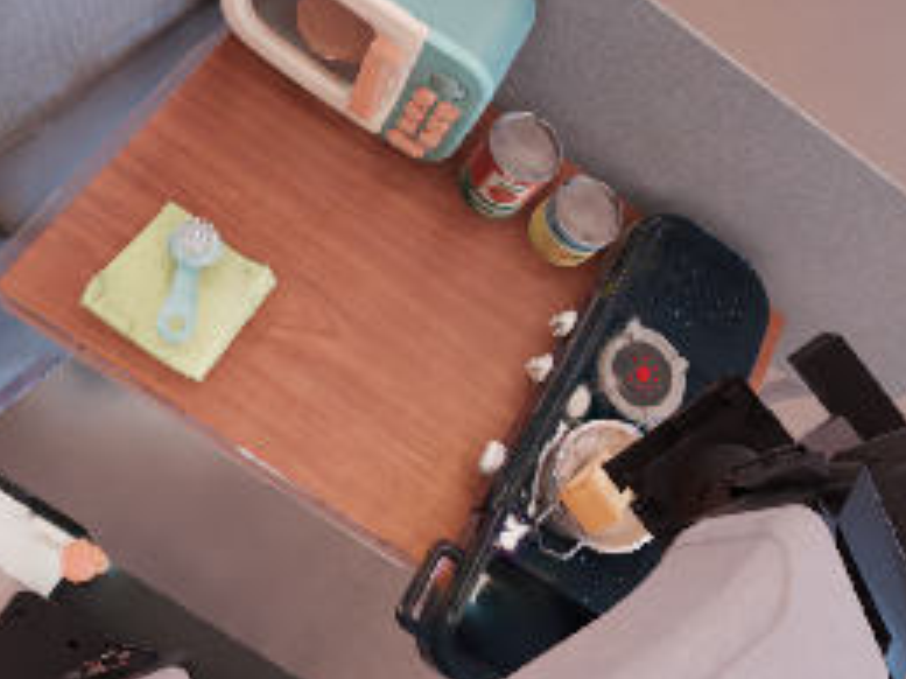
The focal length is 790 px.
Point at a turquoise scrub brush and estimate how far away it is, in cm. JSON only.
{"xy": [183, 239], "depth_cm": 61.4}
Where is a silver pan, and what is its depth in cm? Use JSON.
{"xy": [610, 432], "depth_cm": 62.9}
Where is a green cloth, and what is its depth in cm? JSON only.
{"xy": [222, 299], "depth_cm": 62.4}
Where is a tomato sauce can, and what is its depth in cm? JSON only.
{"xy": [498, 194], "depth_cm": 68.2}
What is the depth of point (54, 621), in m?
0.520
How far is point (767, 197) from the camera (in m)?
0.691
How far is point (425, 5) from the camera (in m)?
0.586
